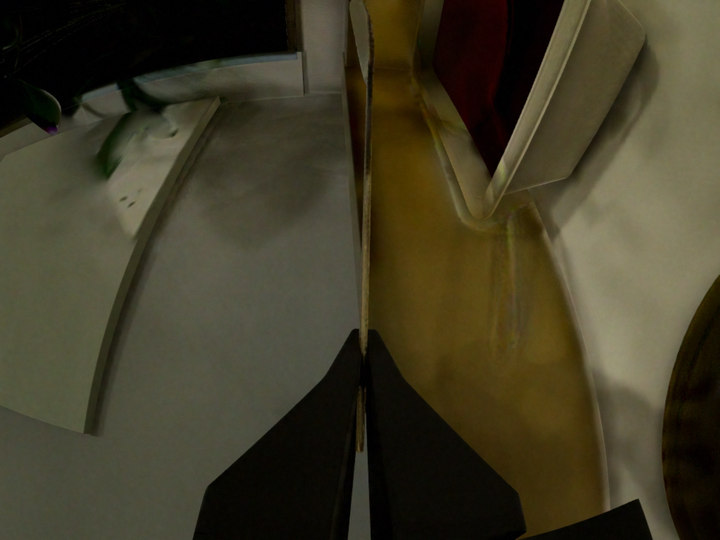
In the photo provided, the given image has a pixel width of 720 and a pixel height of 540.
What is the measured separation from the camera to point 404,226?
16.9cm

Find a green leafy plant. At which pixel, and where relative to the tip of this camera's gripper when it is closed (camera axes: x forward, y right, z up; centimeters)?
(34, 104), offset (3.2, -26.5, 15.9)

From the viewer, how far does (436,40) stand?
21.3 centimetres

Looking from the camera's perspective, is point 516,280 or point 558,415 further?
point 516,280

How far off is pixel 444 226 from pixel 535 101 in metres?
0.089

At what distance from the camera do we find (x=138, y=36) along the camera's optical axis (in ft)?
1.087

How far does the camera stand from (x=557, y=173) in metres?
0.142

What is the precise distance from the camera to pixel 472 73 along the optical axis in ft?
0.539

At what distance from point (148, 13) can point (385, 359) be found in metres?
0.378

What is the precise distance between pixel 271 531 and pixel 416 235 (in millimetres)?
151

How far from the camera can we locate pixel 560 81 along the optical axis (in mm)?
91

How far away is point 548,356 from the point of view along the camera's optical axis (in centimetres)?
13.9

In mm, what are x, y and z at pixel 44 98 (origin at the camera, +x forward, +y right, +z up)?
(142, -249, 135)

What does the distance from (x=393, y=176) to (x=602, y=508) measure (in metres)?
0.223

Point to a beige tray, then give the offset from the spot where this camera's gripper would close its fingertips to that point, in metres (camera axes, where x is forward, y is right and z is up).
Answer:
[567, 69], offset (-0.024, 0.075, 0.098)

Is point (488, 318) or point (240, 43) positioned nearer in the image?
point (488, 318)

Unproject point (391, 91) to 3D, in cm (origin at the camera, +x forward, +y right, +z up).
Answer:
(23.9, 2.6, 14.7)

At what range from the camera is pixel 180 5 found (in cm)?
20.2

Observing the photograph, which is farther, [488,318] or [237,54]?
[237,54]
